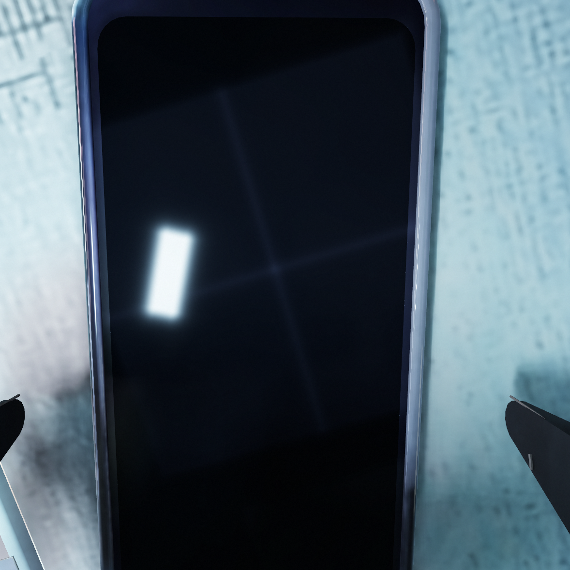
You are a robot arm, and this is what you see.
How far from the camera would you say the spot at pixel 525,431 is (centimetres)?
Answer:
7.7
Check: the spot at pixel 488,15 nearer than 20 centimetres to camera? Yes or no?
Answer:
yes
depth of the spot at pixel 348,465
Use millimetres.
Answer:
100
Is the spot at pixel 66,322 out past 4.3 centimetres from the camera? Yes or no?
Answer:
yes
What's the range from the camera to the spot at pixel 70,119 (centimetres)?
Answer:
10.0
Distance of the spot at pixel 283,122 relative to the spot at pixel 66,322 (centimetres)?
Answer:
7.4
